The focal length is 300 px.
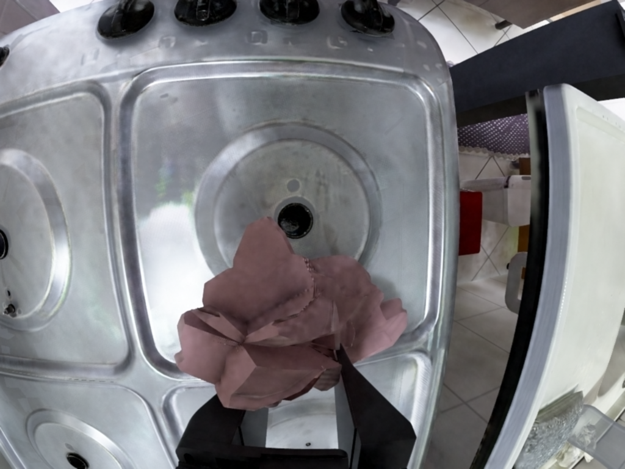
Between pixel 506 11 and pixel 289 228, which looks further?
pixel 506 11

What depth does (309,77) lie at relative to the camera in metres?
0.197

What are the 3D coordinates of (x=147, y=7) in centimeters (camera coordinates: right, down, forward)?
(-11.9, -16.4, 15.2)

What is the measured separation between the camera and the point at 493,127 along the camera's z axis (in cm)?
126.2

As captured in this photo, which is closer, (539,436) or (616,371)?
(539,436)

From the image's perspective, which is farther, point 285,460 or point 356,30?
point 356,30

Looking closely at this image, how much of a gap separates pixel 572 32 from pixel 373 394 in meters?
0.666

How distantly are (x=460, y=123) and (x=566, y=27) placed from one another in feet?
1.639

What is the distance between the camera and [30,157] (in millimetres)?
154

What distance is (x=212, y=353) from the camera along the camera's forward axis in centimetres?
9.4

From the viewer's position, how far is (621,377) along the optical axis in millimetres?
321

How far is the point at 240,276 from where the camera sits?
0.119 metres

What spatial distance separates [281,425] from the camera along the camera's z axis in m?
0.224

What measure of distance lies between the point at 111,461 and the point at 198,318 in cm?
26.7

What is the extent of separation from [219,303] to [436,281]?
0.602ft

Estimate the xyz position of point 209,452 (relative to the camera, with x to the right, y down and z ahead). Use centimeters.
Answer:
(-3.5, 7.4, 7.9)

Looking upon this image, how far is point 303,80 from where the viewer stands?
0.643 ft
